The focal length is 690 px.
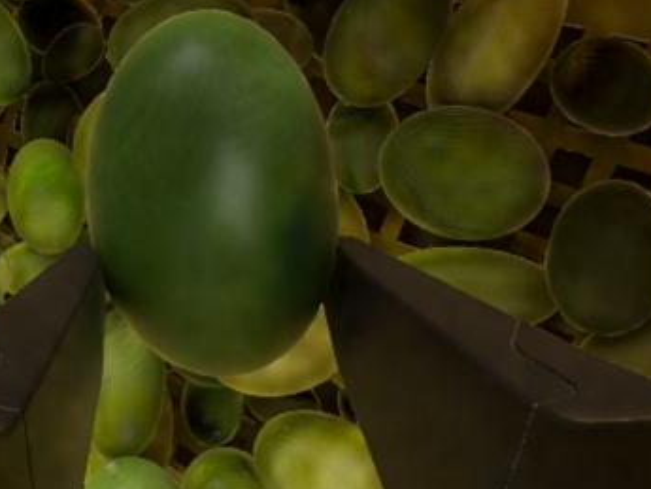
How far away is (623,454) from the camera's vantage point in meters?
0.06

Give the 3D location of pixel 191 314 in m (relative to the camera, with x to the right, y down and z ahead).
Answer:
(-0.019, 0.010, 0.092)

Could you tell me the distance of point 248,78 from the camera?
80 mm

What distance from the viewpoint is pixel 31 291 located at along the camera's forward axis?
0.261 ft

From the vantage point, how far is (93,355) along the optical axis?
0.289 ft

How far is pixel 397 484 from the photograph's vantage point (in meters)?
0.09

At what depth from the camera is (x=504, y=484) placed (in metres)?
0.07

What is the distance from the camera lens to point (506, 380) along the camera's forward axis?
0.234 ft

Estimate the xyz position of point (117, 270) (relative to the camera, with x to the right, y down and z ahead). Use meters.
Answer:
(-0.029, 0.004, 0.091)

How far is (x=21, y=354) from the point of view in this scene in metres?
0.06

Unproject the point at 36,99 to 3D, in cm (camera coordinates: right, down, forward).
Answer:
(-12.7, -6.4, 27.9)

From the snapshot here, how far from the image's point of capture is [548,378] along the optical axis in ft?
0.24
